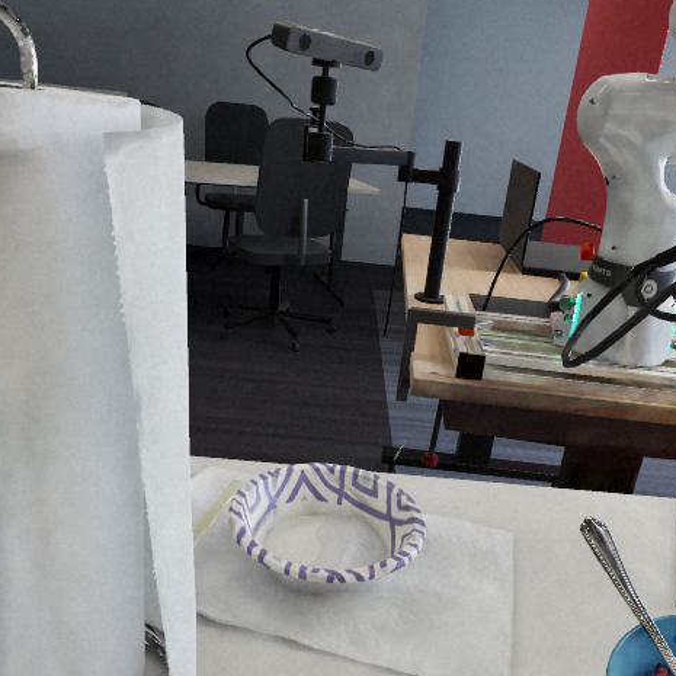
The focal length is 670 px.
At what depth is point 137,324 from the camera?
23.4cm

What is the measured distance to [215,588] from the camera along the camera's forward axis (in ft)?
1.530

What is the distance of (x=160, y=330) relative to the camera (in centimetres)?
24.7

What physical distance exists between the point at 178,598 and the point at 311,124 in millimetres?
935

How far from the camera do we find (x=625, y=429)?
3.163 ft

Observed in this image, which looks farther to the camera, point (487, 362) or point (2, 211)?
point (487, 362)

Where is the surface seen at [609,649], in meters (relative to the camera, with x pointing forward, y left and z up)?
(0.451, -0.186, -0.213)

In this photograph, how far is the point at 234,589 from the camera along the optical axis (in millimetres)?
467

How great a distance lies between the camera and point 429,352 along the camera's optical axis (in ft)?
3.436

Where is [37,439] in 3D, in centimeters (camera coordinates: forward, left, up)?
(24.8, 11.0, -3.7)

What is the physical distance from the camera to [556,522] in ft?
1.942

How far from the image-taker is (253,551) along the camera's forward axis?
0.459 meters

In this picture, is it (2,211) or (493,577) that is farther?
(493,577)

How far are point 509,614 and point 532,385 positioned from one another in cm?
53.4

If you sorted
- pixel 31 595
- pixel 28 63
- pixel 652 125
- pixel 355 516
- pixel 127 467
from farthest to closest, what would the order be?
1. pixel 652 125
2. pixel 355 516
3. pixel 127 467
4. pixel 31 595
5. pixel 28 63

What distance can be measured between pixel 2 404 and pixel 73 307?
4.1 centimetres

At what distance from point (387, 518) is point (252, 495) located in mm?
111
